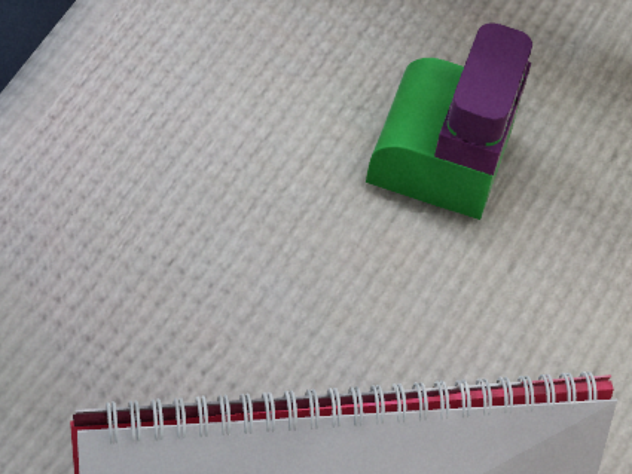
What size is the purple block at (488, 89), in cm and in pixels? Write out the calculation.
Real size ≈ 7.2 cm
Edges: (462, 165), (511, 28)
Size in pixels = √((511 - 462)² + (165 - 28)²) = 145 px
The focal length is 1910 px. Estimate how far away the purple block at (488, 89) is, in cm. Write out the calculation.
Distance = focal length × real size / size in pixels = 1910 × 7.2 / 145 = 94.8 cm
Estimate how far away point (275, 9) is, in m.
1.04
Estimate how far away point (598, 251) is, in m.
0.99
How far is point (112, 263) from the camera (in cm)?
94.7
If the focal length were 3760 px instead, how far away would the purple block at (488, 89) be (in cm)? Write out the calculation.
Distance = focal length × real size / size in pixels = 3760 × 7.2 / 145 = 186.7 cm
